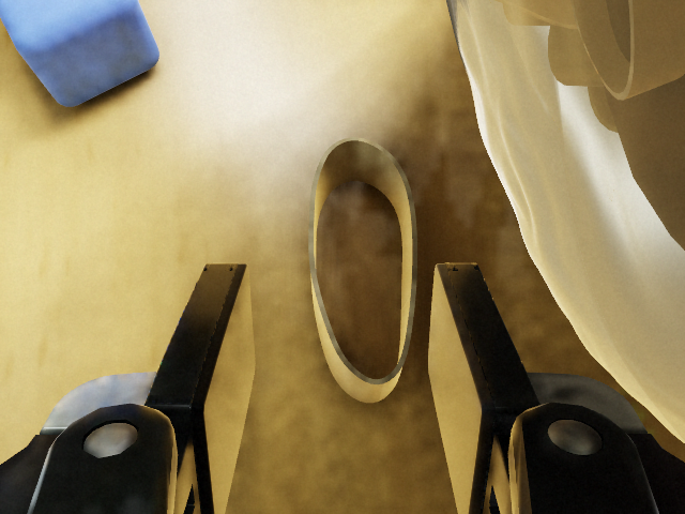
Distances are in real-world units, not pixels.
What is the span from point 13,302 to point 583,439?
12.9 cm

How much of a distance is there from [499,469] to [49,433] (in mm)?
50

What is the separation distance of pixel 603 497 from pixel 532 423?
0.010 metres

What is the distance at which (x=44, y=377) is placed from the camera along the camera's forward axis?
5.43 inches

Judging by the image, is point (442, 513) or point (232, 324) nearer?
point (232, 324)

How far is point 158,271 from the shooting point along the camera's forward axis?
145 millimetres

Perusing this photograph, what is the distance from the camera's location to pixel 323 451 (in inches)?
5.25

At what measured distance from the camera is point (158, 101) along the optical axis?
15.8 centimetres

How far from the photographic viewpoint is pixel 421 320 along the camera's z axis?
0.464 ft

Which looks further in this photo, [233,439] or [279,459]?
[279,459]

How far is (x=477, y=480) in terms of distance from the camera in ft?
0.241

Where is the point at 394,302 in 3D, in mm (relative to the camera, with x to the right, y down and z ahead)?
(12, 10, 143)

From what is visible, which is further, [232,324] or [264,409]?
[264,409]

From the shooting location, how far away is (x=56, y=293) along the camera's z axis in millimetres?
143

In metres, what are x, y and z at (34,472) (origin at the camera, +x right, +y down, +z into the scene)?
(-0.032, 0.022, 0.065)

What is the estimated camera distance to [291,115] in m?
0.157

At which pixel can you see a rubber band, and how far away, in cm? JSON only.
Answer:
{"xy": [375, 171], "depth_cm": 14.6}

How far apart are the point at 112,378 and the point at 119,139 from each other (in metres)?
0.092
